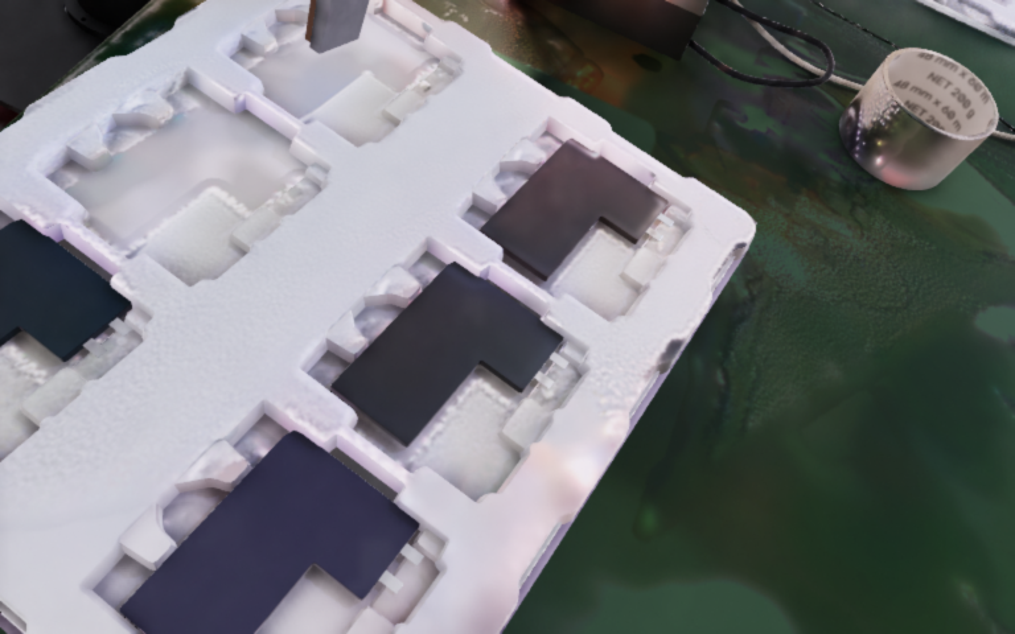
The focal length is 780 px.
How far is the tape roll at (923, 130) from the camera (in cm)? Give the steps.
Actual span ≈ 10.4 cm
Opposite edges: (865, 169), (965, 68)
Span in pixels = √((965 − 865)² + (169 − 68)²) = 142 px
Depth = focal length × actual span / span in pixels = 780 × 10.4 / 142 = 57.1 cm
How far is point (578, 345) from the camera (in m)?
0.328
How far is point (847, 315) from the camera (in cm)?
50.4
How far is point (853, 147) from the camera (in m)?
0.579
